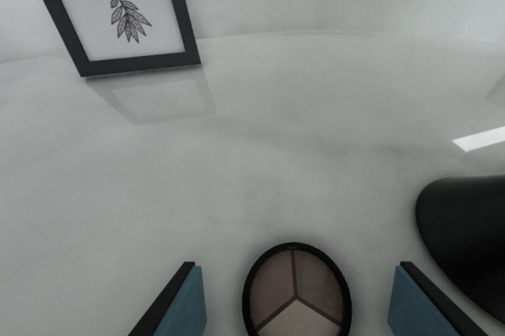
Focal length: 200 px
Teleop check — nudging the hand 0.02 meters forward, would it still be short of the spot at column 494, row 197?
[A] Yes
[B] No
A
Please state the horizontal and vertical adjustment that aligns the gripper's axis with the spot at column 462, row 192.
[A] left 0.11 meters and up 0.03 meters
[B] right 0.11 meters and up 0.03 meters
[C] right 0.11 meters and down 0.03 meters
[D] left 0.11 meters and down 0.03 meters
B
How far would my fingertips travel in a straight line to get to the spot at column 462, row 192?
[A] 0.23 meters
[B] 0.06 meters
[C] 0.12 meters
C
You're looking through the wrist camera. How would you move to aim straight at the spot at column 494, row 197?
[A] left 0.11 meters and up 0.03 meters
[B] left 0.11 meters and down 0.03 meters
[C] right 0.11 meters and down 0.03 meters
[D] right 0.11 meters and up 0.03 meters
D
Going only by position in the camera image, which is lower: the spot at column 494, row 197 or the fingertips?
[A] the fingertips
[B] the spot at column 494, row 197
A
